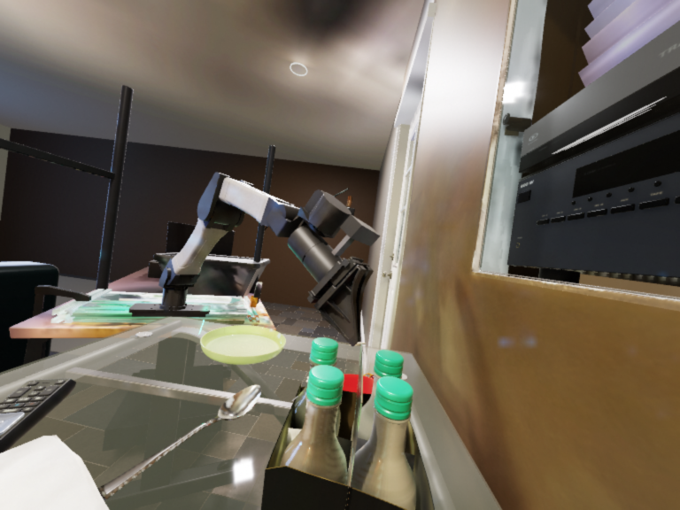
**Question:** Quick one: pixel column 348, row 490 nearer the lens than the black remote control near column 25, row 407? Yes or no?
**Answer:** Yes.

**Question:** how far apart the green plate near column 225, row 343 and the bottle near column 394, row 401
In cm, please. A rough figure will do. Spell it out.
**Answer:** Fifty-three centimetres.

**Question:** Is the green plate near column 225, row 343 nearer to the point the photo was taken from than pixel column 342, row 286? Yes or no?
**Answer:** No.

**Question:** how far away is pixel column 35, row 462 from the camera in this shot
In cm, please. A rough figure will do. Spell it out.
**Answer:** Twenty-two centimetres.

